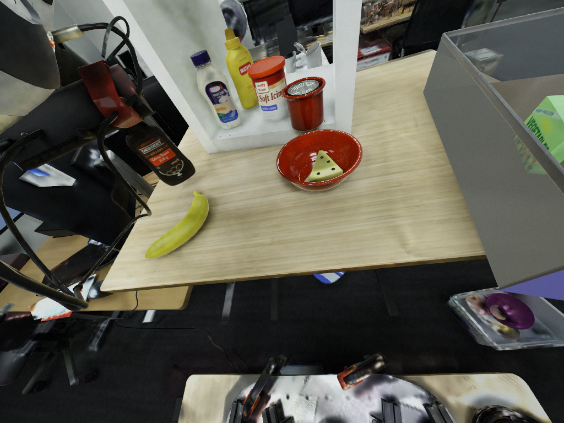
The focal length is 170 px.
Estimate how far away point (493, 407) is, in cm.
28.3
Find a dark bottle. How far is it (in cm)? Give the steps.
Pixel: (158, 161)
Edge pixels: (148, 166), (172, 142)
Apparent size = √((172 − 148)² + (166 − 142)²) = 34 px
Real size ≈ 7.4 cm
Distance = focal length × real size / apparent size = 170 × 7.4 / 34 = 37.0 cm
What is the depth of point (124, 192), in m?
0.708
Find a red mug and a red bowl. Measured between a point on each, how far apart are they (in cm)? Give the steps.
Red mug: pixel (308, 108), depth ≈ 36.4 cm
Red bowl: pixel (348, 156), depth ≈ 35.0 cm
Difference in the image plane ≈ 13.2 cm
Depth difference = 36.4 − 35.0 = 1.4 cm
Straight-line distance = √(difference in the image plane² + depth difference²) = √(13.2² + 1.4²) = 13.3 cm
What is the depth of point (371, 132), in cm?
41.3
